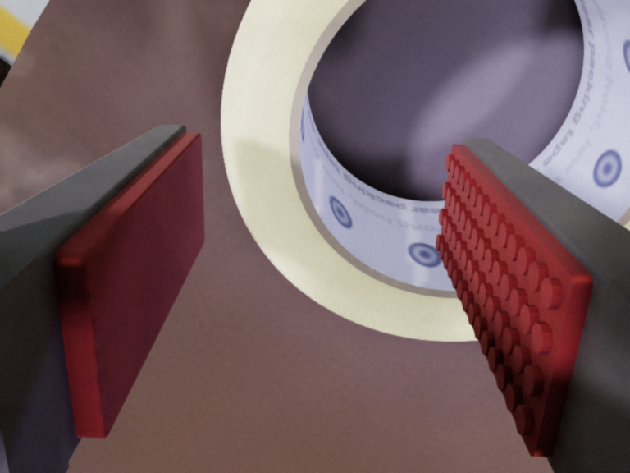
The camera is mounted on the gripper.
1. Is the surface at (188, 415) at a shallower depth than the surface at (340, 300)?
nope
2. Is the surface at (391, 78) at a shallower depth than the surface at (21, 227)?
nope
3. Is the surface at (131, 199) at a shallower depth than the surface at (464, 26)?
yep
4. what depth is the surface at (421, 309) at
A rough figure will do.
approx. 15 cm
